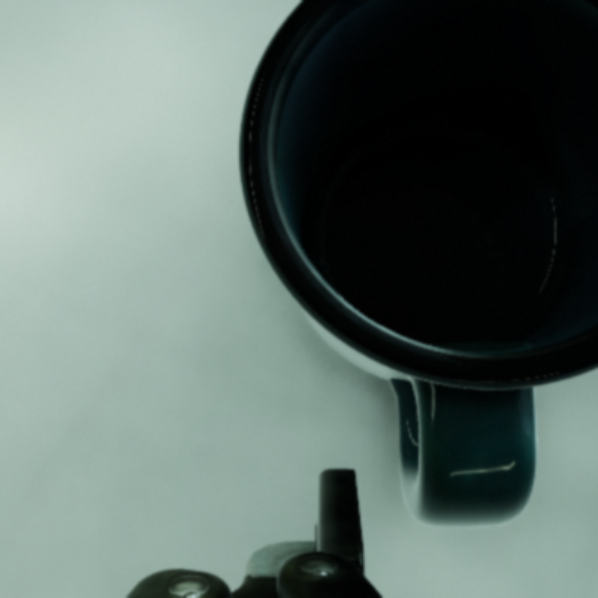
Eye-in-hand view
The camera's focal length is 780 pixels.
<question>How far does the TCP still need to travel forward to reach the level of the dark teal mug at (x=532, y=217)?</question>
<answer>9.7 cm.</answer>
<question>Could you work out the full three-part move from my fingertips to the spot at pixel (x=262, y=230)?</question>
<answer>4.6 cm left, 5.6 cm up, 1.1 cm forward.</answer>
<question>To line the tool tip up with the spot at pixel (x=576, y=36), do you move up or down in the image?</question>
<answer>Up.</answer>
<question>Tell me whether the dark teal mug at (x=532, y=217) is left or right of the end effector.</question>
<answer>Right.</answer>
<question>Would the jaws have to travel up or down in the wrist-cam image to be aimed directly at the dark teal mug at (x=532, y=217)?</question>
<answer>Up.</answer>
